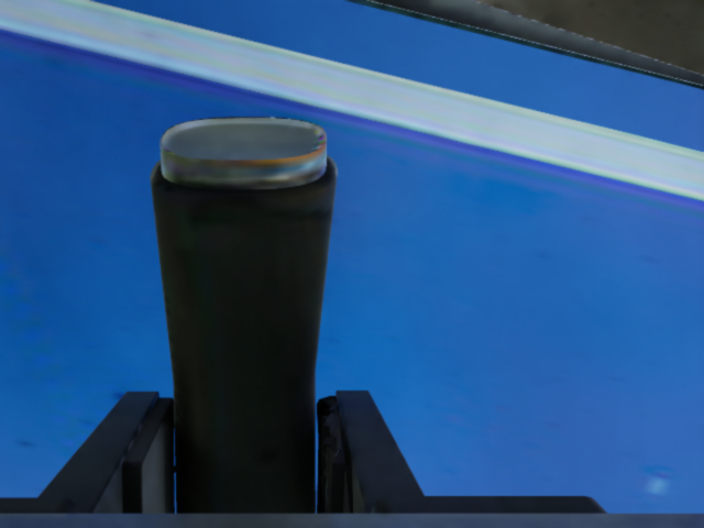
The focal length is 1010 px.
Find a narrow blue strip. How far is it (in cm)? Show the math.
Position in the image: (477, 64)
Endpoints: (396, 76), (411, 17)
Size in pixels = √((411 - 396)² + (76 - 17)²) = 61 px
Actual size ≈ 1.4 cm
Distance from the camera = focal length × actual size / size in pixels = 1010 × 1.4 / 61 = 23.2 cm
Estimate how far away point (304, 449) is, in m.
0.180
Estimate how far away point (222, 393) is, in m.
0.173
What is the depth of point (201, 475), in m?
0.178
